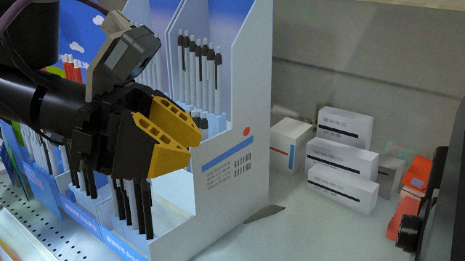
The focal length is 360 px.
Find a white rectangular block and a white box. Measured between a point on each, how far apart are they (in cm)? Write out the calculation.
White rectangular block: pixel (334, 124), depth ≈ 70.3 cm
White box: pixel (338, 154), depth ≈ 67.4 cm
Gap in the image plane ≈ 5.6 cm
Depth gap = 70.3 − 67.4 = 2.9 cm
Total distance = √(gap in the image plane² + depth gap²) = √(5.6² + 2.9²) = 6.3 cm
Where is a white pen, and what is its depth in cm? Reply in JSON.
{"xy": [193, 74], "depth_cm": 55.3}
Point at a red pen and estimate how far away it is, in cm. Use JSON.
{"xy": [76, 72], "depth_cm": 58.2}
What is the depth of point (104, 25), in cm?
33.1
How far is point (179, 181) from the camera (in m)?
0.529
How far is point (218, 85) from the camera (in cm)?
52.8
